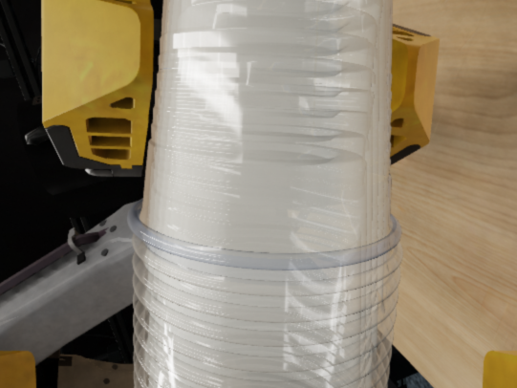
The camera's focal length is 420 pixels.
With respect to the gripper tips, the lateral displacement of point column 132, row 381 is 11.9 centimetres to the left.
Measured from the fingertips, point column 115, row 296 is 23.1 centimetres away.
To be level with point column 132, row 381, the gripper must still advance 28.1 centimetres.
For the fingers to point right at point column 132, row 381, the wrist-cam view says move down.
